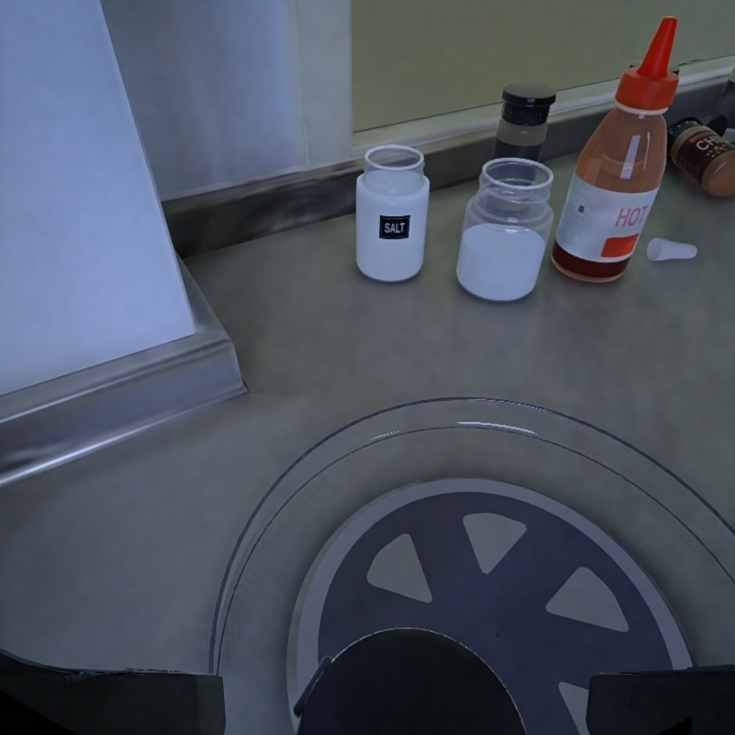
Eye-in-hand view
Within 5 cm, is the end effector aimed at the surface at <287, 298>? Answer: nope
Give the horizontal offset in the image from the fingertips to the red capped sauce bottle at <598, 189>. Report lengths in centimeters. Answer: right by 14.6 cm
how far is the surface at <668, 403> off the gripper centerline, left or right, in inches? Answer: right by 6.6 in
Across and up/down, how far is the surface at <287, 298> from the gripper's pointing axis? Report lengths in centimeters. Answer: left by 6.5 cm, up by 5.2 cm
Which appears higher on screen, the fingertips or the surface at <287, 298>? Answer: the surface at <287, 298>
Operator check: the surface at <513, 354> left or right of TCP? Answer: right
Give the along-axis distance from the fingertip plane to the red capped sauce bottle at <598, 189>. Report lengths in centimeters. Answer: 28.1 cm
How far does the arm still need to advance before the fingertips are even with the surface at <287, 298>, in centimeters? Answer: 29.5 cm
